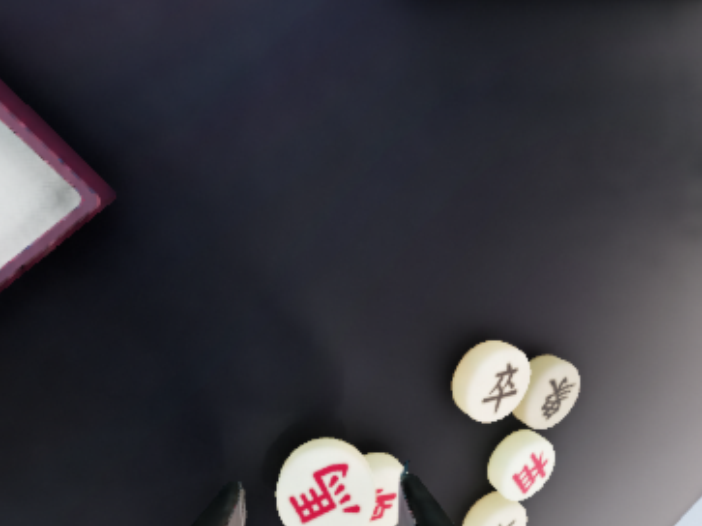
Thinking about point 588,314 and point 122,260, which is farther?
point 588,314

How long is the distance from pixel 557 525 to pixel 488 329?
0.415 ft

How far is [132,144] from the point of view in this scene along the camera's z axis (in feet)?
0.236

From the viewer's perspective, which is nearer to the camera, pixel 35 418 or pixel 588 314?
pixel 35 418

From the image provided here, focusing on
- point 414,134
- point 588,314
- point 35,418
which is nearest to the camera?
point 35,418

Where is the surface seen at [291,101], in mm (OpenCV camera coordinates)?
(-13, -34, 83)

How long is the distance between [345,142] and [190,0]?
0.039 m

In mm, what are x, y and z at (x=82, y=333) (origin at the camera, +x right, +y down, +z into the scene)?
(-56, 15, 74)

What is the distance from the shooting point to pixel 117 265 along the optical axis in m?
0.074

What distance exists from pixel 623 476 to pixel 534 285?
142 mm

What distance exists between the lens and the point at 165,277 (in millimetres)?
79

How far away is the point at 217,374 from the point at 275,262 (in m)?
0.031

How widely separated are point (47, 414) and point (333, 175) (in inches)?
3.20

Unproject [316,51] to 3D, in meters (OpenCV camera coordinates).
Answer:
(-0.008, -0.044, 0.084)

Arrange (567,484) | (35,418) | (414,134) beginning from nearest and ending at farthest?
(35,418)
(414,134)
(567,484)

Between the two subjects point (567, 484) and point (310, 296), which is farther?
point (567, 484)

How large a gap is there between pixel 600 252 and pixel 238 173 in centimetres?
12.8

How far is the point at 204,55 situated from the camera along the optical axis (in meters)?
0.075

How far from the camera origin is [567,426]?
15.7cm

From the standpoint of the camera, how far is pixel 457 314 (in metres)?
0.117

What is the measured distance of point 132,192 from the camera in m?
0.073

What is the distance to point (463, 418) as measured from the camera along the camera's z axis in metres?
0.128

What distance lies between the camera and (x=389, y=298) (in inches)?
4.12
